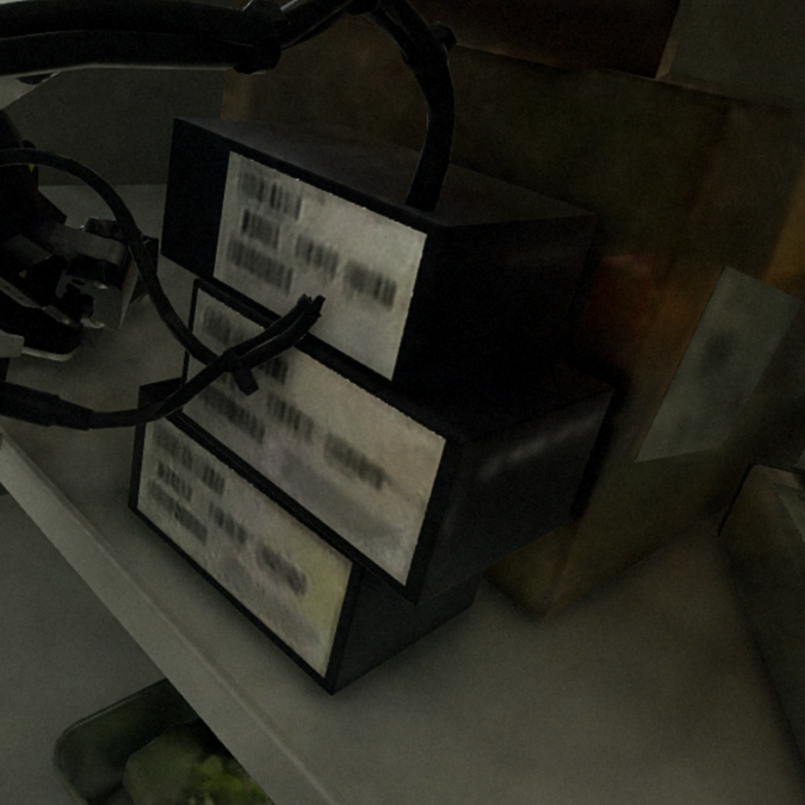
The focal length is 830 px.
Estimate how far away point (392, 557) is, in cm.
21.6
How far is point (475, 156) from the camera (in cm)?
28.9
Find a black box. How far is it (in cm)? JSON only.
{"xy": [302, 184], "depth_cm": 22.0}
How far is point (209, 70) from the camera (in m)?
0.757
